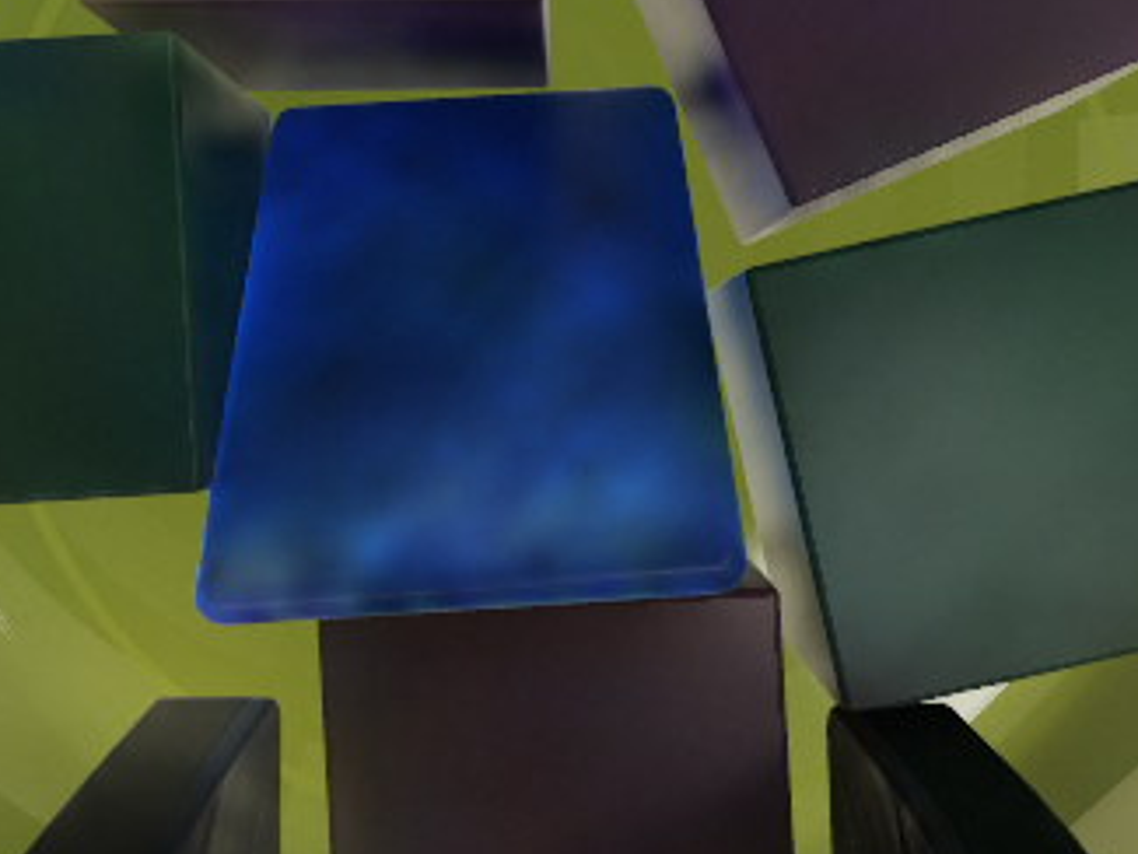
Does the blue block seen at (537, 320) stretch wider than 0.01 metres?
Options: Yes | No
Yes
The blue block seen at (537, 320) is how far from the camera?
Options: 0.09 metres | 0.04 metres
0.09 metres
